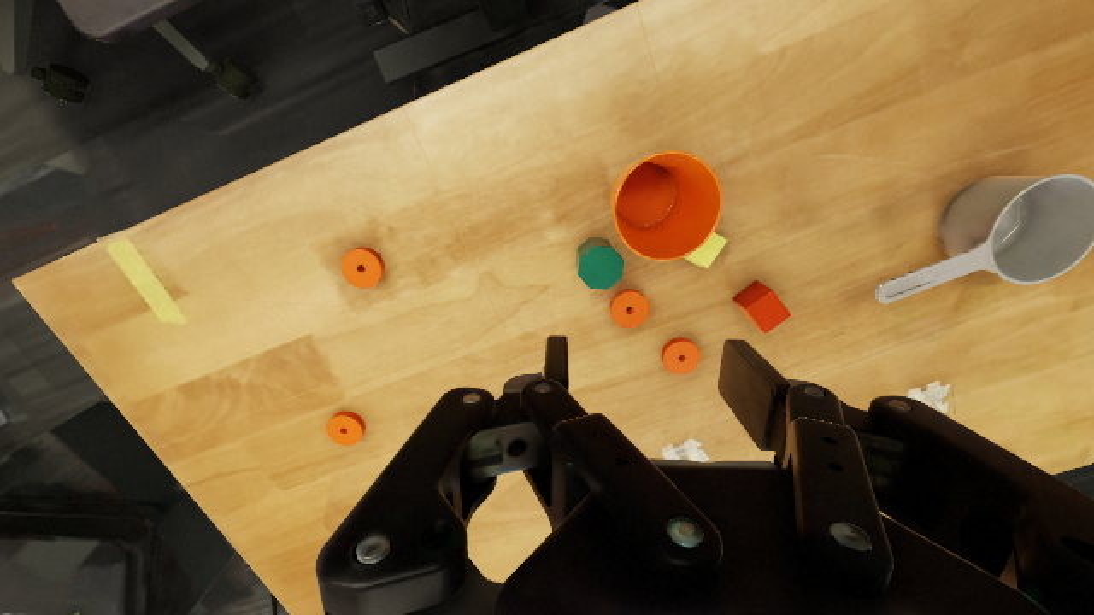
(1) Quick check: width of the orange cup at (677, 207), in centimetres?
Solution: Approx. 7.7 centimetres.
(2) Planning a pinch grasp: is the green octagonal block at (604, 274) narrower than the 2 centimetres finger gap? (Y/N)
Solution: N.
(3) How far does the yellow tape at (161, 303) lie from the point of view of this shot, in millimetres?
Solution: Approx. 430 millimetres.
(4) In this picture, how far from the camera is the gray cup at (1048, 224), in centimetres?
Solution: Approx. 38.7 centimetres.
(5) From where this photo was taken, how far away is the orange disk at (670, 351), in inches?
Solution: Approx. 17.3 inches.
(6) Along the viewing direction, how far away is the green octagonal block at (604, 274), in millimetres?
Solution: Approx. 385 millimetres.
